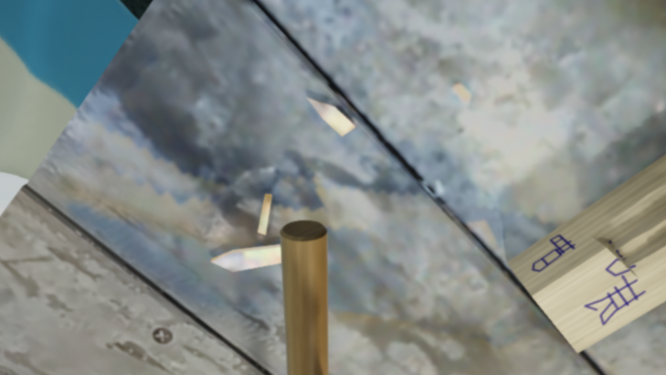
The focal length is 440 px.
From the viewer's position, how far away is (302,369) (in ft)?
0.40

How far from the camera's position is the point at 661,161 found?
15.2 centimetres

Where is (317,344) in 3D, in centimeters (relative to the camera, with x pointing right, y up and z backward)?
(-0.4, -4.3, -12.0)

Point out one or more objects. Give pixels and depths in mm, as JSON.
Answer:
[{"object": "wood chip", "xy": [247, 254], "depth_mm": 166}]

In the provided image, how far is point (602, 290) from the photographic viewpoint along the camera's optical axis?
0.14m

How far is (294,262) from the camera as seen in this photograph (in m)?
0.11

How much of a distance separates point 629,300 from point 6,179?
0.52m

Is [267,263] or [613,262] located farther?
[267,263]

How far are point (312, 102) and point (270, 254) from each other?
5.8 cm

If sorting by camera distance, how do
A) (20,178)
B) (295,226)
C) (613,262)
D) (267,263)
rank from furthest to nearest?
(20,178)
(267,263)
(613,262)
(295,226)

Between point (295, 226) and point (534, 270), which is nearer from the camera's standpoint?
point (295, 226)

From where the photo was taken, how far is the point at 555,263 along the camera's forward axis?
0.15 m

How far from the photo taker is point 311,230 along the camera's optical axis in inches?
4.46

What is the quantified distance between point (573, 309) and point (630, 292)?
19 millimetres

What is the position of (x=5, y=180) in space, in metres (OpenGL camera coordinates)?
(-0.323, 0.006, -0.442)

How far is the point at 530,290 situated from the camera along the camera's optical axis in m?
0.15

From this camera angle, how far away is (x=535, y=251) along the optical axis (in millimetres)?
160

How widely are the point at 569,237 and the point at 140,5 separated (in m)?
0.38
